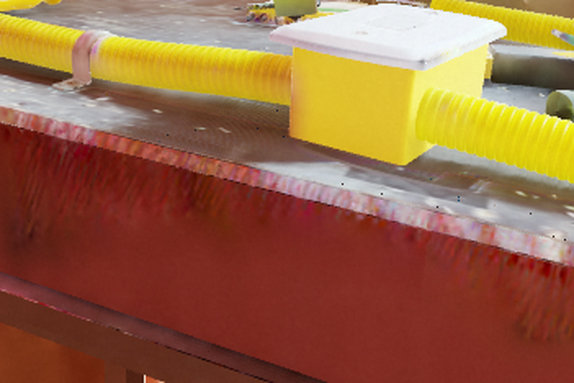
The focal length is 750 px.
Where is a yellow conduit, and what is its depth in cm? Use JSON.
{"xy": [107, 59], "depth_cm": 39.1}
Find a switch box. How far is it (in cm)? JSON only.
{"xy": [355, 113], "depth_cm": 33.0}
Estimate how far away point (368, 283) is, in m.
0.305
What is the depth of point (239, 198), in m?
0.317
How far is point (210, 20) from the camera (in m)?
0.593
